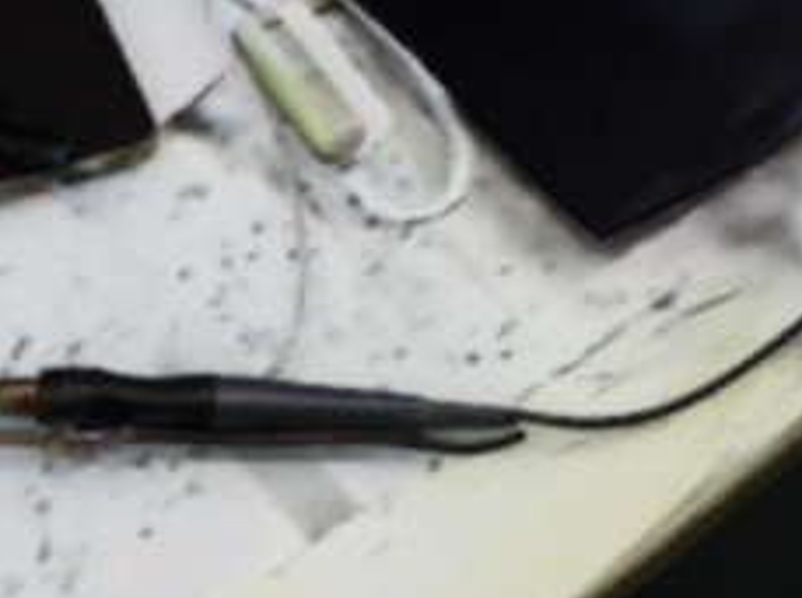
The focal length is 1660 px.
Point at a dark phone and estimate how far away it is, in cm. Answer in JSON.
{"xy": [22, 15], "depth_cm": 60.2}
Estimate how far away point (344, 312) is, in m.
0.561
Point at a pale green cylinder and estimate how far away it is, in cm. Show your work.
Location: (309, 103)
Edge pixels: (243, 14), (351, 156)
Size in the image = sqrt((351 - 243)^2 + (156 - 14)^2) = 178 px
Physical size: about 6.7 cm
Depth = focal length * physical size / size in the image = 1660 * 6.7 / 178 = 62.5 cm
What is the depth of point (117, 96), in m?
0.586
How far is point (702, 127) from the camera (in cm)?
62.2
